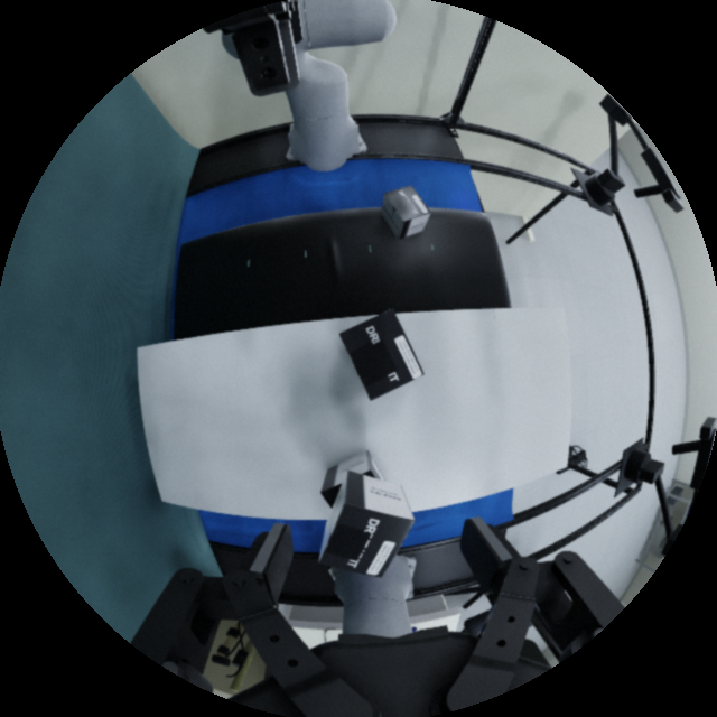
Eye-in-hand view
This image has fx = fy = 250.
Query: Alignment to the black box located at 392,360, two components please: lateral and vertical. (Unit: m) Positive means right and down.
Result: [0.016, -0.088]
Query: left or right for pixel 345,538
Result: left
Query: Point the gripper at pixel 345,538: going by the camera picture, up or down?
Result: down
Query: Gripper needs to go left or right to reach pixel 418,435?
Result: right
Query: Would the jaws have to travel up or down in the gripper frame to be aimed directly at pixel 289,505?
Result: down
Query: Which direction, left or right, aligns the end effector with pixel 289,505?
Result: left
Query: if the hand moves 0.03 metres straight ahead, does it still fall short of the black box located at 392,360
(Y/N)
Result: Y
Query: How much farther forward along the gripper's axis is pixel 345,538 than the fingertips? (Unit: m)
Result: 0.028
